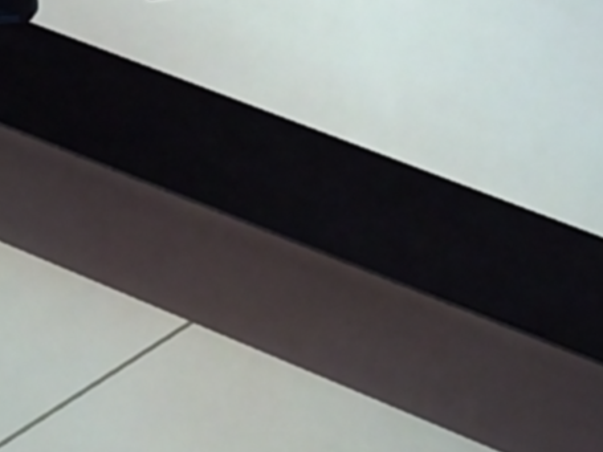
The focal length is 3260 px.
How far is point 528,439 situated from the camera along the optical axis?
258.0 centimetres

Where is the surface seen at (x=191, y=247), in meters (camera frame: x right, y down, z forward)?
(-0.095, 0.018, 2.813)

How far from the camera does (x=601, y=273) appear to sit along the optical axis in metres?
2.650

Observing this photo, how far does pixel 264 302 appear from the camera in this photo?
2738 mm

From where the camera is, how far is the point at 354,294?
276.1cm

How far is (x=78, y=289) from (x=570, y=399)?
1.391 ft

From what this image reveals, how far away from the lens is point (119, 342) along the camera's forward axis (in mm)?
2665

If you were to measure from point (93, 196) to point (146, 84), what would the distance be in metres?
0.111

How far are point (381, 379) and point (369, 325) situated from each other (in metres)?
0.086

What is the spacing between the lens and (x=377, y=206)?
2759 mm

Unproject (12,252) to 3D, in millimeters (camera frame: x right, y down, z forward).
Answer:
(-247, 23, 2783)

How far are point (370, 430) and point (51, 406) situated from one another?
25.3 centimetres

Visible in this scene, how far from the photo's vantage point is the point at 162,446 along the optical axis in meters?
2.532

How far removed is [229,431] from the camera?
2558 millimetres

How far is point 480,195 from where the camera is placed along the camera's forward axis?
8.832 ft

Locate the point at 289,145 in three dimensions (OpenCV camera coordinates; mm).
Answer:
(-10, -69, 2790)
